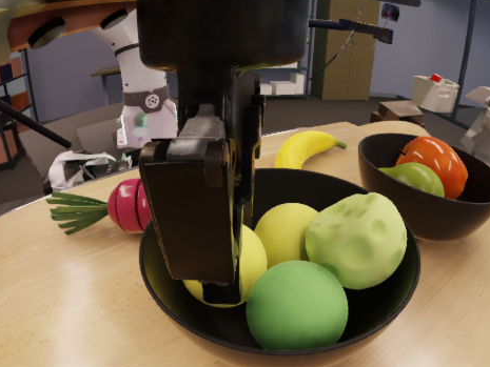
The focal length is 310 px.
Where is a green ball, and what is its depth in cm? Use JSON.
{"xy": [283, 315], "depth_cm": 14.7}
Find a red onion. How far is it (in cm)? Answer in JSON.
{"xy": [91, 209], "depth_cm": 24.9}
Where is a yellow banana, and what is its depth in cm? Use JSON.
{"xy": [292, 149], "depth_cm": 37.0}
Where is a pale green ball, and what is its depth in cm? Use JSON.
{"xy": [359, 256], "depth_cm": 16.5}
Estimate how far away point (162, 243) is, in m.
0.100
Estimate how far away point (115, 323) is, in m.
0.191
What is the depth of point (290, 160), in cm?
35.3
